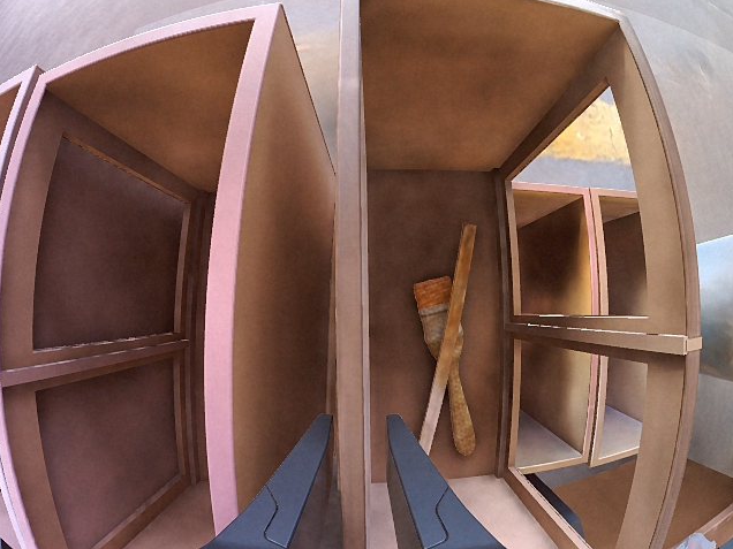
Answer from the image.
The 3D distance between the surface at column 439, row 478 and the brush at column 430, row 291 comes to 195 millimetres.
The z-distance from the camera to the brush at column 430, row 291 is 264 millimetres.
In the depth comparison of the surface at column 438, row 350 and the surface at column 231, row 172, the closer one is the surface at column 231, row 172.
Comparing the surface at column 199, row 24 with the surface at column 439, row 478, the nearer to the camera is the surface at column 439, row 478.
The surface at column 121, row 228 has a depth from the camera of 196 millimetres.
The distance between the camera and the surface at column 453, row 374 comes out to 260 millimetres.
The depth of the surface at column 272, row 414 is 124 millimetres.
Going straight from the surface at column 272, row 414 to the surface at column 453, row 374 covers 171 millimetres.
